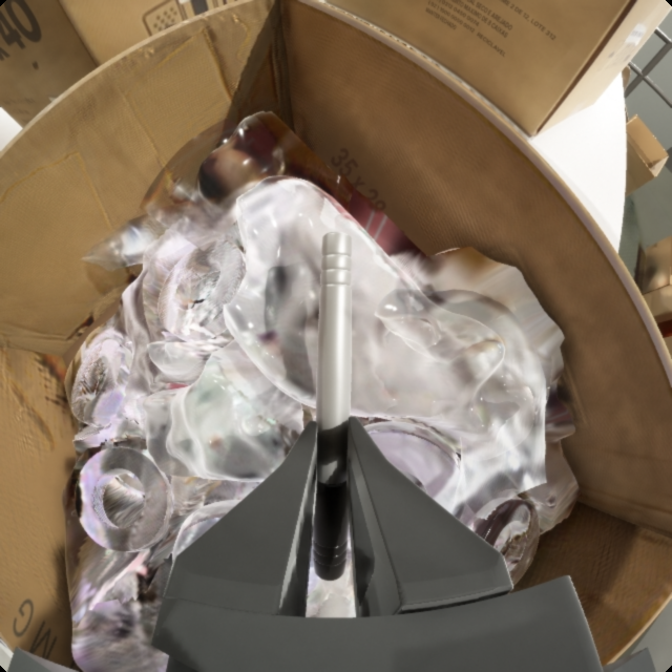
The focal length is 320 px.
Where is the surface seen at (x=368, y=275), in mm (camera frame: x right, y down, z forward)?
(13, -24, 128)

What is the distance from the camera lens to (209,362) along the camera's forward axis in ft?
0.43

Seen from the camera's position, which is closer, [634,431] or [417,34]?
[634,431]

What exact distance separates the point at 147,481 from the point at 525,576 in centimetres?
23.6

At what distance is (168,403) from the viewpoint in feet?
0.47

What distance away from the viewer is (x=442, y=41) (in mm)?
254

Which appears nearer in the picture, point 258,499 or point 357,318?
point 258,499

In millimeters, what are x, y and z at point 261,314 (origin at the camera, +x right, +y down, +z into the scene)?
(-32, -9, 137)

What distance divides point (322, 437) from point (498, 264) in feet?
0.32

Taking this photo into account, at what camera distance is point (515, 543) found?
0.15 m

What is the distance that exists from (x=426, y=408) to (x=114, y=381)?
178 mm

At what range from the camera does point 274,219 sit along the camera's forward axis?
0.13m

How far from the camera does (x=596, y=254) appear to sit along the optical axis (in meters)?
0.07

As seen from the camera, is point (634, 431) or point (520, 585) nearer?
point (634, 431)

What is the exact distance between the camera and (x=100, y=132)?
0.11 metres

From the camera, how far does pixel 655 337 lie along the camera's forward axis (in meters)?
0.07

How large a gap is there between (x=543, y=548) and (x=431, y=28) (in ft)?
1.69
